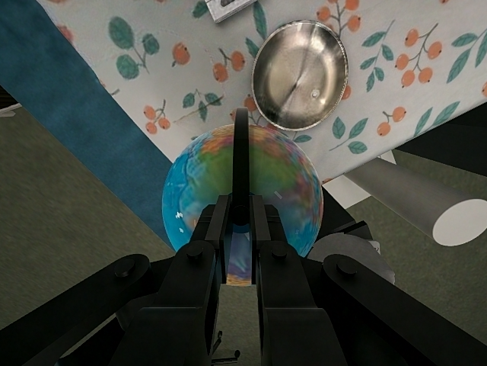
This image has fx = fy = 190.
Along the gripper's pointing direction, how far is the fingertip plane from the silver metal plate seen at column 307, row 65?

9.6 in

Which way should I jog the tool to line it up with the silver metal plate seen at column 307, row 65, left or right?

Right

